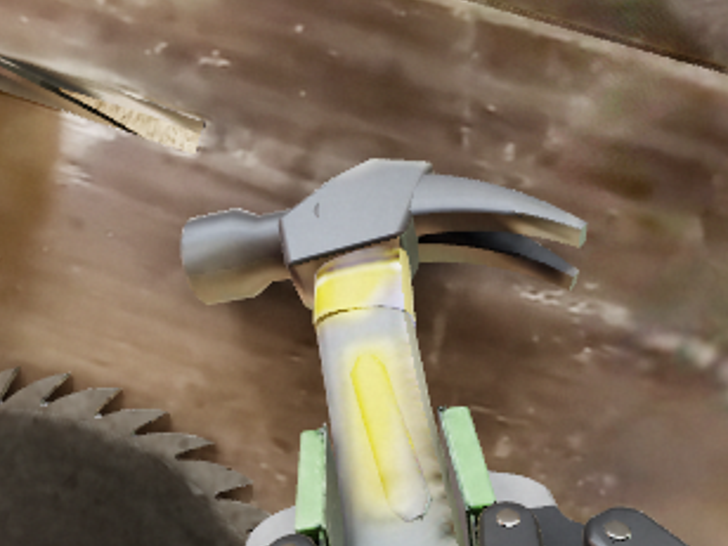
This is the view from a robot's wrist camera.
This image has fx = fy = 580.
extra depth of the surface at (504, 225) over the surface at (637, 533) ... 82 millimetres.
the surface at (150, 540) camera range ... 221 millimetres.
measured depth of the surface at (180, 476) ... 223 millimetres.
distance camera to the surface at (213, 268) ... 198 millimetres.
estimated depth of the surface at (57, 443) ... 225 millimetres.
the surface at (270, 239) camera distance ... 200 millimetres.
